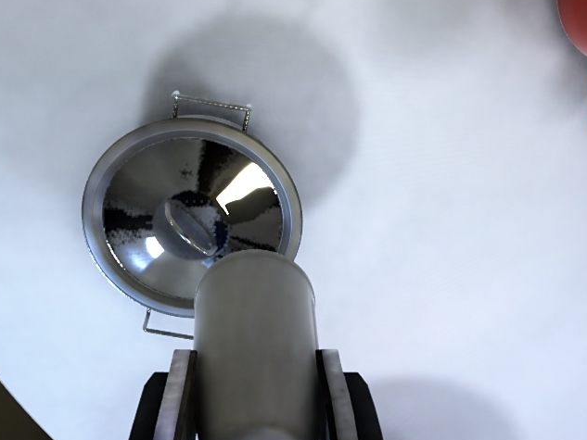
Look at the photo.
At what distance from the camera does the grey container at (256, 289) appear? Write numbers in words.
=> one hundred sixty millimetres
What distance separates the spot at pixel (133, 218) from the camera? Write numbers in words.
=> two hundred twenty-nine millimetres
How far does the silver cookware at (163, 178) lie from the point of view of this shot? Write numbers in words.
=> two hundred twenty-two millimetres
